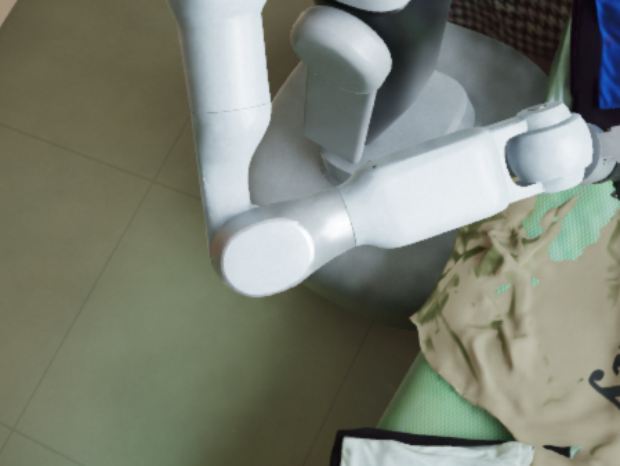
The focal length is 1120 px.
[INFO] camera range to the spot at (x=438, y=150) (metres): 1.23
[INFO] viewer distance to the spot at (x=483, y=357) (metres): 1.62
[INFO] depth to the spot at (x=470, y=67) (metres): 2.04
[INFO] more distant of the spot at (x=347, y=450) / the spot at (x=278, y=151): spot at (x=278, y=151)
[INFO] lens-to-spot at (x=524, y=407) distance (metres): 1.58
[INFO] the spot at (x=283, y=126) depth value (metres): 2.10
[INFO] Euclidean the spot at (x=438, y=150)–the spot at (x=470, y=67) (metres): 0.85
